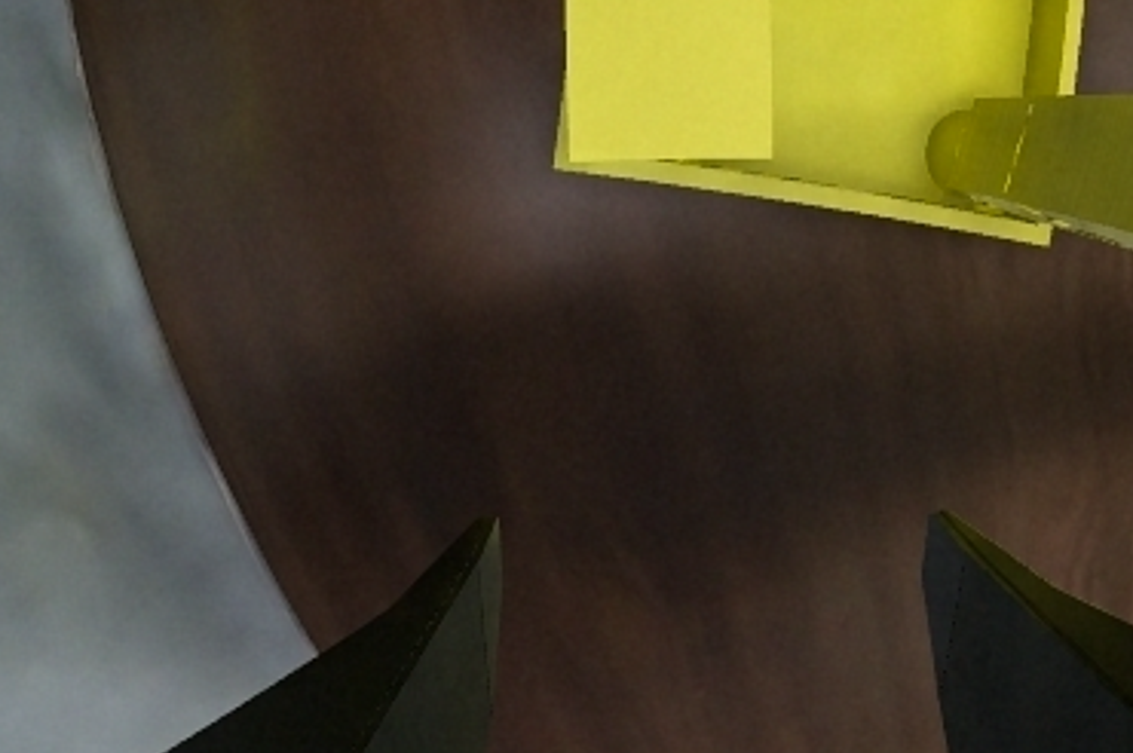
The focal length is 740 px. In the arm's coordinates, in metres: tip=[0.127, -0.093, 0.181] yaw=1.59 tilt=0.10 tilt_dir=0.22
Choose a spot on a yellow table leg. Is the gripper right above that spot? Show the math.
Yellow table leg: at (687, 19)
Going straight down, the gripper lands at: (669, 324)
Gap right in the picture ~ -0.003 m
Gap up in the picture ~ 0.083 m
Picture right, in the arm's axes = (cos(yaw), sin(yaw)) = (cos(1.59), sin(1.59)) = (-0.019, 1.000)
Picture up, in the arm's axes = (-sin(yaw), cos(yaw)) = (-1.000, -0.019)
Move = gap right * picture right + gap up * picture up = -0.003 * (-0.019, 1.000) + 0.083 * (-1.000, -0.019) = (-0.083, -0.005) m
Target = tip + move = (0.127, -0.093) + (-0.083, -0.005) = (0.044, -0.098) m
Distance to move = sqrt((-0.083)**2 + (-0.005)**2) = 0.083 m
Lined up (within 0.02 m)? 0.083 >= 0.02, so no
